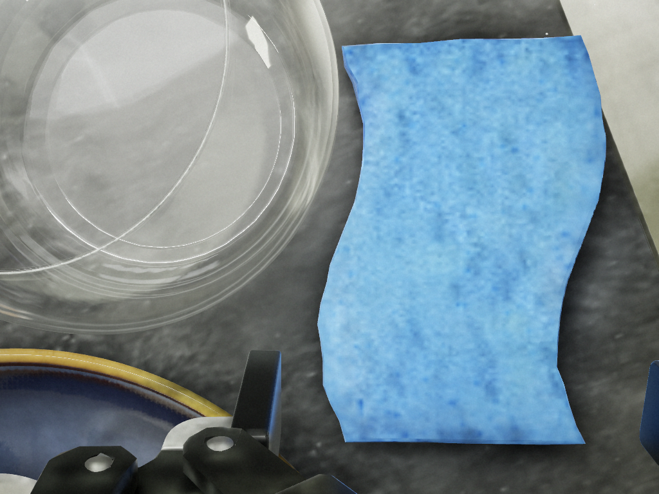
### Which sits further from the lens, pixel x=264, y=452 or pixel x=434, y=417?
Pixel x=434, y=417

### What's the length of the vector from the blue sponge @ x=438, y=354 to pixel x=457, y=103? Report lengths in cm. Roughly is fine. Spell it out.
Seven centimetres

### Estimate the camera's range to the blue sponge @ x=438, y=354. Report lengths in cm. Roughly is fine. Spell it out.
Twenty centimetres

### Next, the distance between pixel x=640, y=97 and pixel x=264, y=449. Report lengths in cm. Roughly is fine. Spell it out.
Thirty-two centimetres

